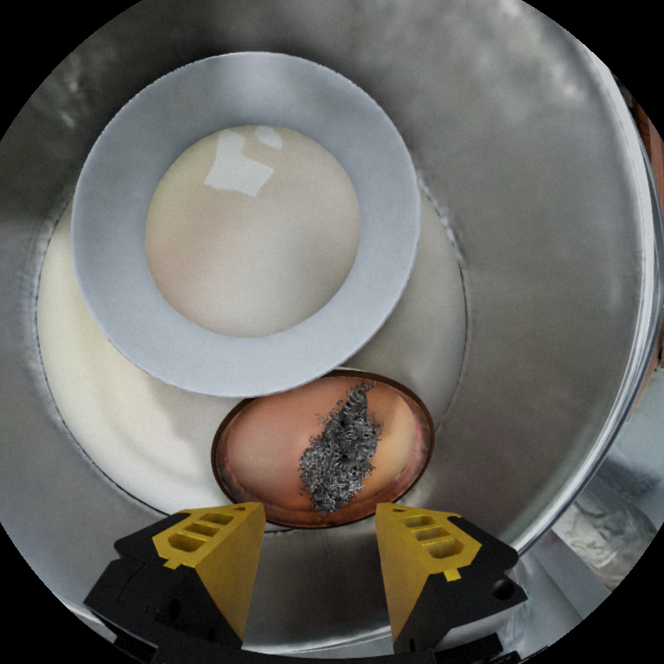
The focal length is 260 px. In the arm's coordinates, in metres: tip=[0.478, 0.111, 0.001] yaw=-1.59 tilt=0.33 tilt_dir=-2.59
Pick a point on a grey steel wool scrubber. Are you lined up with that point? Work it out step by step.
Grey steel wool scrubber: pixel (331, 471)
Where the gripper would land: (310, 463)
Error right in the image: about 0.010 m
Error up in the image: about -0.006 m
Image right, in the arm's axes = (cos(yaw), sin(yaw)) = (cos(-1.59), sin(-1.59)) = (-0.019, -1.000)
Image up, in the arm's axes = (-sin(yaw), cos(yaw)) = (1.000, -0.019)
Move = error right * image right + error up * image up = 0.010 * (-0.019, -1.000) + (-0.006) * (1.000, -0.019) = (-0.006, -0.010) m
Target = tip + move = (0.478, 0.111) + (-0.006, -0.010) = (0.472, 0.101) m
Distance to move = sqrt((-0.006)^2 + (-0.010)^2) = 0.012 m
Lined up (within 0.02 m)? 0.012 < 0.02, so yes
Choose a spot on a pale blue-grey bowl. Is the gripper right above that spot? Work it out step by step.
Pale blue-grey bowl: pixel (352, 320)
Where the gripper would land: (310, 463)
Error right in the image: about 0.022 m
Error up in the image: about 0.077 m
Image right, in the arm's axes = (cos(yaw), sin(yaw)) = (cos(-1.59), sin(-1.59)) = (-0.019, -1.000)
Image up, in the arm's axes = (-sin(yaw), cos(yaw)) = (1.000, -0.019)
Move = error right * image right + error up * image up = 0.022 * (-0.019, -1.000) + 0.077 * (1.000, -0.019) = (0.077, -0.023) m
Target = tip + move = (0.478, 0.111) + (0.077, -0.023) = (0.555, 0.088) m
Distance to move = sqrt(0.077^2 + (-0.023)^2) = 0.080 m
Lined up (within 0.02 m)? 0.080 >= 0.02, so no
